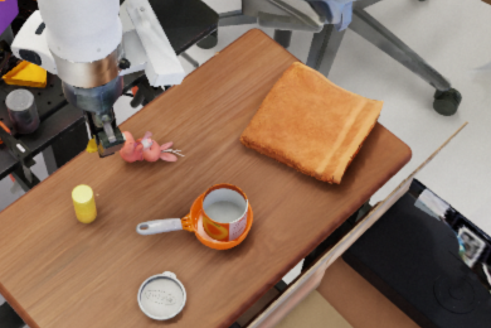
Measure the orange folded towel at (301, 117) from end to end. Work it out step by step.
True size ≈ 16.9 cm
Edges: (263, 99), (361, 145)
Size in pixels = √((361 − 263)² + (145 − 99)²) = 108 px
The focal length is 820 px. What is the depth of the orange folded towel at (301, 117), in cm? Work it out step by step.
Depth = focal length × true size / size in pixels = 820 × 16.9 / 108 = 128.3 cm
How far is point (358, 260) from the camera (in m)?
1.250
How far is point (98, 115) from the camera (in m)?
1.010
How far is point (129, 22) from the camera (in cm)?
100.8
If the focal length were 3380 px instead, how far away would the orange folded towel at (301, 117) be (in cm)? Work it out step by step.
Depth = focal length × true size / size in pixels = 3380 × 16.9 / 108 = 528.9 cm
